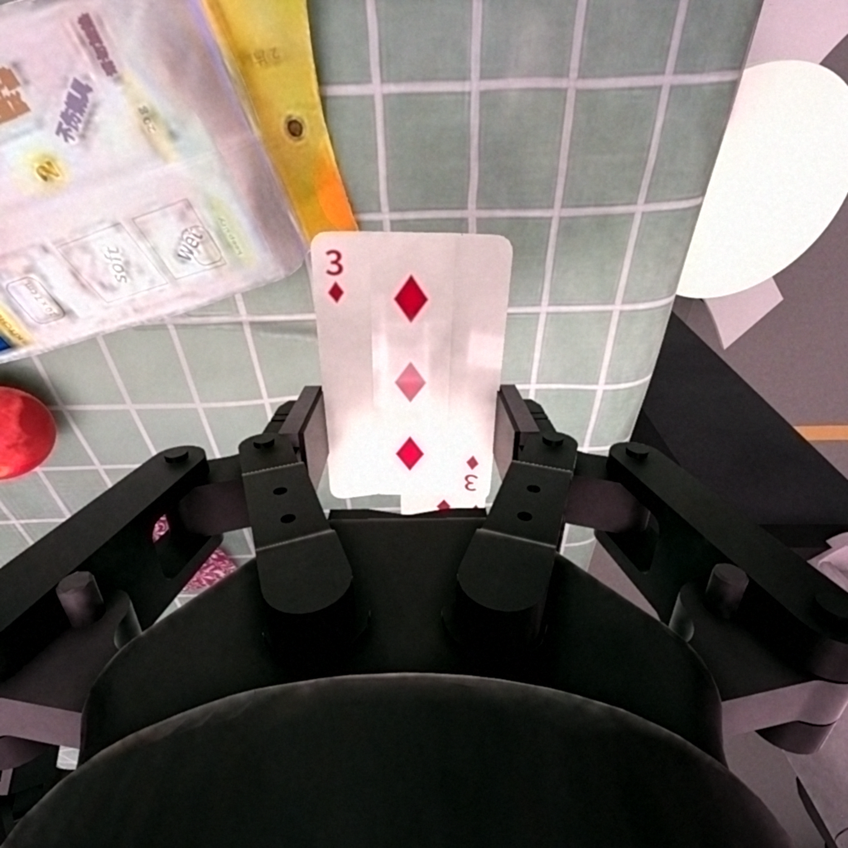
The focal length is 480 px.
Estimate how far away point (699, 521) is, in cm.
8.9
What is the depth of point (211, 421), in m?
0.28
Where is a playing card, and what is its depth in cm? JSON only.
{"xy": [426, 315], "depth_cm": 14.2}
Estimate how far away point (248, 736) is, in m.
0.03
